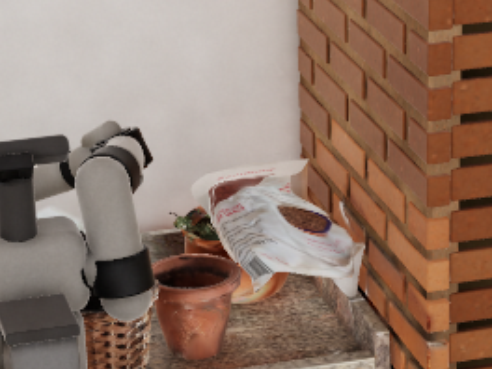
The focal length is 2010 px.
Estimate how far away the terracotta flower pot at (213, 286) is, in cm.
373.6
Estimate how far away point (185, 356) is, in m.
3.592
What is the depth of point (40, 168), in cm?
340.4
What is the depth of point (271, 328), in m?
3.702
